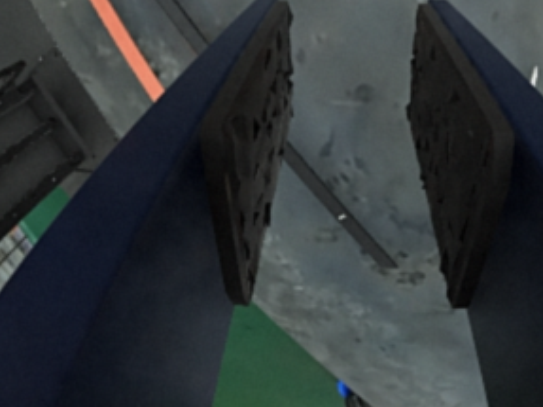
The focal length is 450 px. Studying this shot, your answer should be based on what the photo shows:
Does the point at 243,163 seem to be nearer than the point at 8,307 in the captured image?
No

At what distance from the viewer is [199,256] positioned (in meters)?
0.042

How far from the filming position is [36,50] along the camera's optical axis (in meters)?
0.588

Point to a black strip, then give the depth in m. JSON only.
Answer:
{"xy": [175, 14], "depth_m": 0.160}

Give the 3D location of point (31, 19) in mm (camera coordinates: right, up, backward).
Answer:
(-360, 241, -562)

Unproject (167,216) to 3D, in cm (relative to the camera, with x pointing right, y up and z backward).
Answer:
(-0.8, -0.1, -3.4)

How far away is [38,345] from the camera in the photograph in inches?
0.85

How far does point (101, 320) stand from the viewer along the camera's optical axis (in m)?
0.024

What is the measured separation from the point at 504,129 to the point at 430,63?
3.2 cm

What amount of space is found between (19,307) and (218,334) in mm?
28

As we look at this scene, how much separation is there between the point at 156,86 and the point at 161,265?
16.3 centimetres

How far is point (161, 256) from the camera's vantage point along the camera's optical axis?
33 mm

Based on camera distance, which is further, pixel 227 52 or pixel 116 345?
pixel 227 52

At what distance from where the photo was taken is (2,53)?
0.613 m

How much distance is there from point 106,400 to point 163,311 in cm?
1.0

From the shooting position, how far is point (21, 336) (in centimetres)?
2.2

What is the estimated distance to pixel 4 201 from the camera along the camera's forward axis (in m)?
0.510
